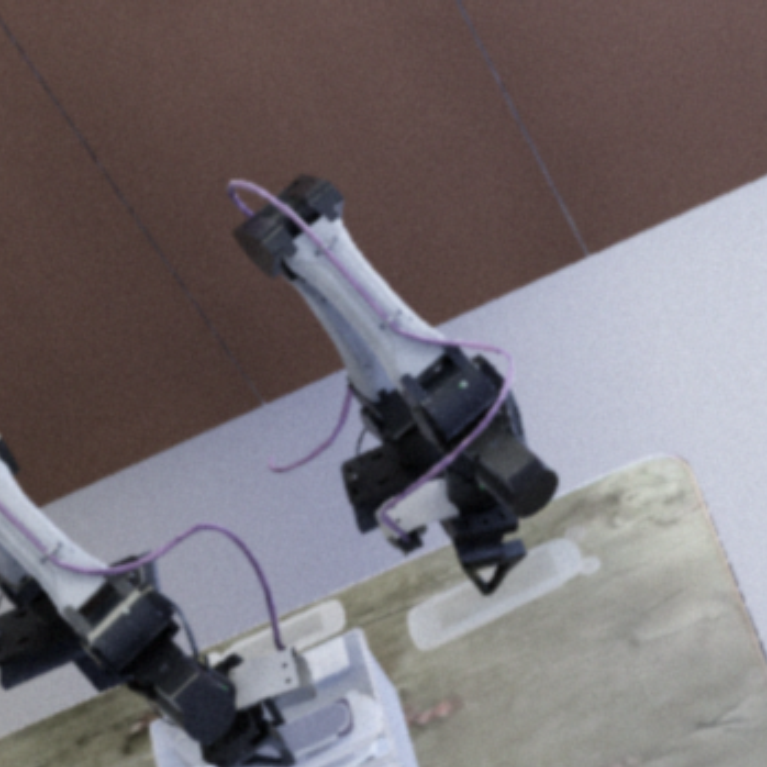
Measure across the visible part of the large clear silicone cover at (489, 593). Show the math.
True span ≈ 20.1 cm
Edges: (408, 632), (579, 550)
Span in pixels = √((579 - 408)² + (632 - 550)²) = 190 px
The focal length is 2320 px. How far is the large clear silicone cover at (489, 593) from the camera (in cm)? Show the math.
Depth = focal length · true span / span in pixels = 2320 · 20.1 / 190 = 245.4 cm
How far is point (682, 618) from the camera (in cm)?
232.9
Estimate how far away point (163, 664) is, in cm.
219.4
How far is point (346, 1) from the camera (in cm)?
343.5
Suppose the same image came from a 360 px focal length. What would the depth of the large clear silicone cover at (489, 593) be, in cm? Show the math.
Depth = focal length · true span / span in pixels = 360 · 20.1 / 190 = 38.1 cm
